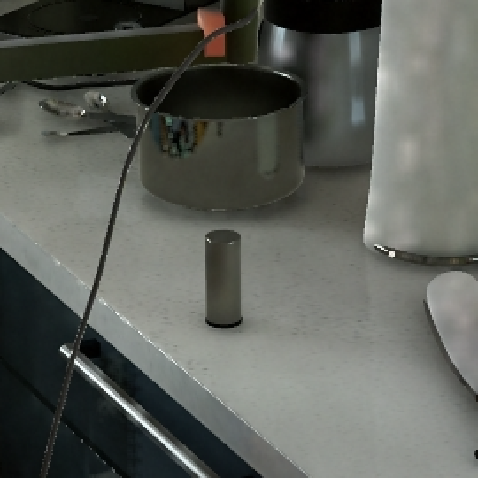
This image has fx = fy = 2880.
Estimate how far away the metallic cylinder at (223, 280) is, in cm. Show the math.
Physical size: about 8.6 cm
Opposite edges: (223, 230), (223, 327)
Size in pixels = 327 - 230 = 97 px
Distance = focal length * physical size / size in pixels = 2880 * 8.6 / 97 = 255.3 cm
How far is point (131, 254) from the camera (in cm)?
270.4
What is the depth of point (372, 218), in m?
2.677
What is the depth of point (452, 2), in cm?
255.7
